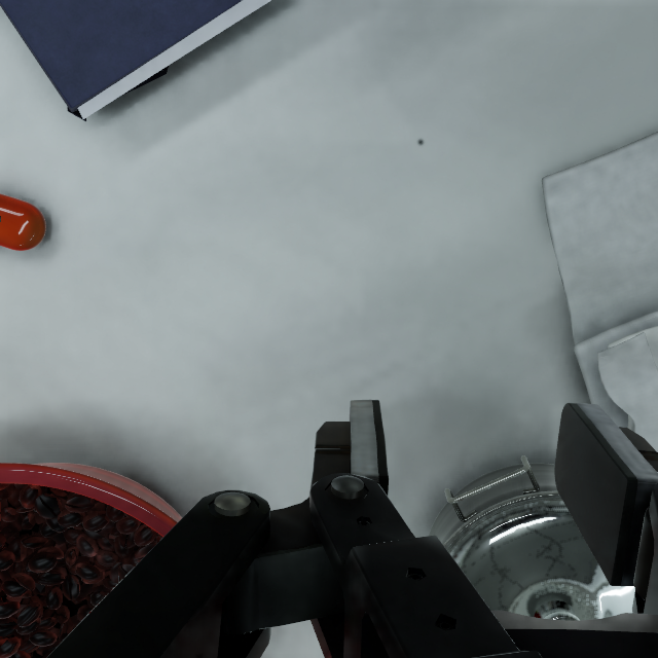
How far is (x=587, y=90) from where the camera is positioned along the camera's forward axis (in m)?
0.27

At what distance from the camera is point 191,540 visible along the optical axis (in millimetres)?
108

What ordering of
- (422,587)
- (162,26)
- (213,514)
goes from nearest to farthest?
(422,587) → (213,514) → (162,26)

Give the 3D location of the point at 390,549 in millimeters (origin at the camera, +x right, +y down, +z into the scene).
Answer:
(8, 29, 98)

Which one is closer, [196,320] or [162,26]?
[162,26]

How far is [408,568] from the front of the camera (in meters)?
0.09

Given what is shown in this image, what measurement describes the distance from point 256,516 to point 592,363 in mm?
208

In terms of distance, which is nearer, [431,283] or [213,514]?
[213,514]

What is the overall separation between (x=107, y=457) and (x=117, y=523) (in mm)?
36

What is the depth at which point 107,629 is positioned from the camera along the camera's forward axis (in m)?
0.09

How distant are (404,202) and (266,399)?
3.79 inches

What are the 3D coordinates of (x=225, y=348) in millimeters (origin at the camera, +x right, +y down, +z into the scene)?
(-41, 8, 299)

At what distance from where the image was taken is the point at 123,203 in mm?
282

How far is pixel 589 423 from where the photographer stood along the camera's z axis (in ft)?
0.50

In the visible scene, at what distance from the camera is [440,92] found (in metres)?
0.27

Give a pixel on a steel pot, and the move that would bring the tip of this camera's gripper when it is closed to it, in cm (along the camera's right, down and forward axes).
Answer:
(500, 487), offset (3.5, 3.7, 12.3)

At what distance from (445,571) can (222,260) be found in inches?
8.28

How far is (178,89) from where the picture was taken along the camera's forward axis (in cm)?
26.9
